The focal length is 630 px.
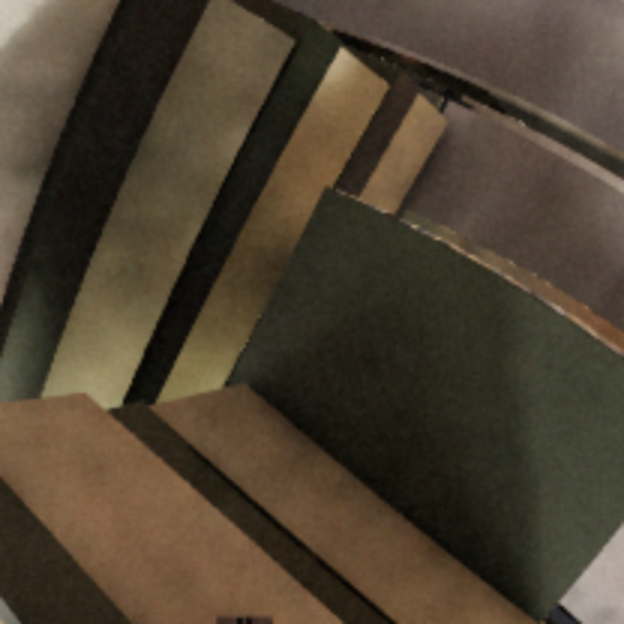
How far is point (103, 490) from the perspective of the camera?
210 mm

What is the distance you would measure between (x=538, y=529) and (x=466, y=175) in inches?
14.37

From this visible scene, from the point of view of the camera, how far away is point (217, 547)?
209 millimetres

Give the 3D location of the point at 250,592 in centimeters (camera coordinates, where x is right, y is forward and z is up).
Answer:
(-2.0, 19.4, -9.3)

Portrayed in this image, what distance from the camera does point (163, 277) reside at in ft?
1.307

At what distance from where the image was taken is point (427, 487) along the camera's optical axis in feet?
1.047

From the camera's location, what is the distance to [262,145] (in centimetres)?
40.1

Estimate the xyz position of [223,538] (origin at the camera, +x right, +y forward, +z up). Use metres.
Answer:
(-0.032, 0.216, -0.082)

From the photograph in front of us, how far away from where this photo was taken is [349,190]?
1.675 ft

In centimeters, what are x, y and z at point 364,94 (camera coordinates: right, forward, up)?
(4.1, 45.3, 16.3)

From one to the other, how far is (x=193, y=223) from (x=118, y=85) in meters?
0.120

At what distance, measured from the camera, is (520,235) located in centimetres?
54.0

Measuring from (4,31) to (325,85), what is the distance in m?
0.226

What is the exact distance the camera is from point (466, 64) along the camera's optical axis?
0.564m

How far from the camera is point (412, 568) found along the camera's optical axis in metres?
0.286
